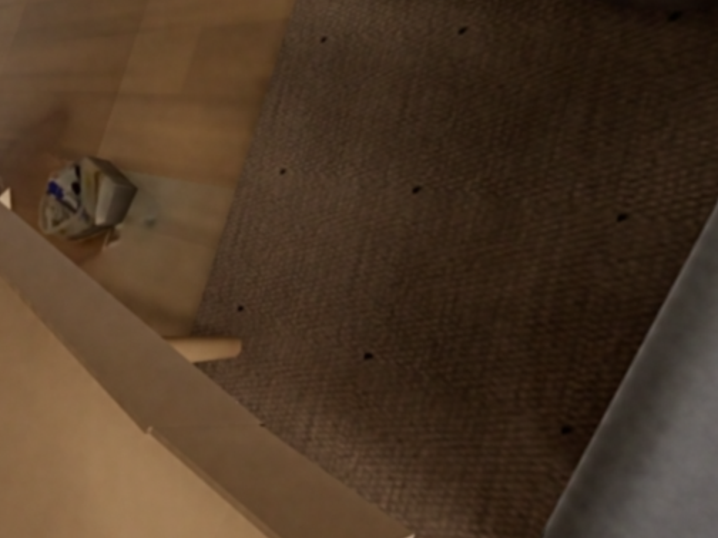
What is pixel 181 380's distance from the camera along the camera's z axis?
0.552 ft

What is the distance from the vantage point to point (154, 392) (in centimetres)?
14.9

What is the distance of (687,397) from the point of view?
348 millimetres

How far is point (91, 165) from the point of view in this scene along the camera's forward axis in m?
0.821

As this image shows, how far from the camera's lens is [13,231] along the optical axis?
8.97 inches

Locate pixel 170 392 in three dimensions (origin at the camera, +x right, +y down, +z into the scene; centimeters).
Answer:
(-5.8, 3.6, 15.5)

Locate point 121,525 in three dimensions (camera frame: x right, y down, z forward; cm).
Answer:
(-8.8, 9.1, 18.7)

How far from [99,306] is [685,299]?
0.328 m

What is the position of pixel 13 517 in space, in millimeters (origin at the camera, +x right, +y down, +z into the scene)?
(-150, 106, 214)

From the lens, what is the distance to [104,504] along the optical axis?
193 mm

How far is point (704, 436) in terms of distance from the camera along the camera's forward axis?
1.120 feet

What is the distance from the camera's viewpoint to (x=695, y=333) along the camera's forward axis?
0.356m

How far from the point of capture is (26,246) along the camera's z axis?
21.5 centimetres
